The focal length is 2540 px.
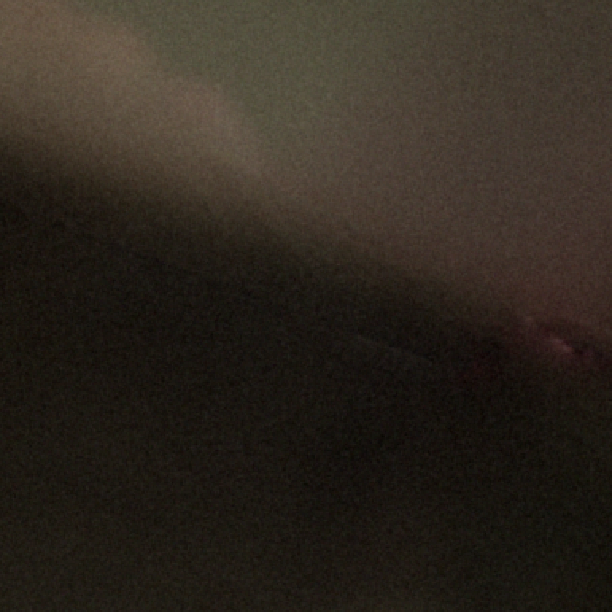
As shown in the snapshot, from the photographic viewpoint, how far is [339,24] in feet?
7.03

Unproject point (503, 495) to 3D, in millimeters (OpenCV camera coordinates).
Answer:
(185, 178, 2385)

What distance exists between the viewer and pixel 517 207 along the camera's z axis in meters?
2.20

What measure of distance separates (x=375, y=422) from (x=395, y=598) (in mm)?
217

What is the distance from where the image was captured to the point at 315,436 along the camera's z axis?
2.41 metres

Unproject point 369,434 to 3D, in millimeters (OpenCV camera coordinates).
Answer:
(60, 121, 2388)

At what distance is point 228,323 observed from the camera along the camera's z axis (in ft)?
7.74

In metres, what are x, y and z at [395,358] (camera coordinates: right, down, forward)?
(0.081, 0.048, 2.328)

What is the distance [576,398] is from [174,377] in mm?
388

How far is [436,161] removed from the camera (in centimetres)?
219.4

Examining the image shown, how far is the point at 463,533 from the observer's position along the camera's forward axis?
2425 millimetres

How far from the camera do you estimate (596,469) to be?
233.6 cm

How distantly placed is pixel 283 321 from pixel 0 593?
51.1cm

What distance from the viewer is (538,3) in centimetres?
207.9

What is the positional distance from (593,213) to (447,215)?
131mm

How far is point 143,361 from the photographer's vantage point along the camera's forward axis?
241.4 cm

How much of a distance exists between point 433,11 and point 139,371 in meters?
0.51
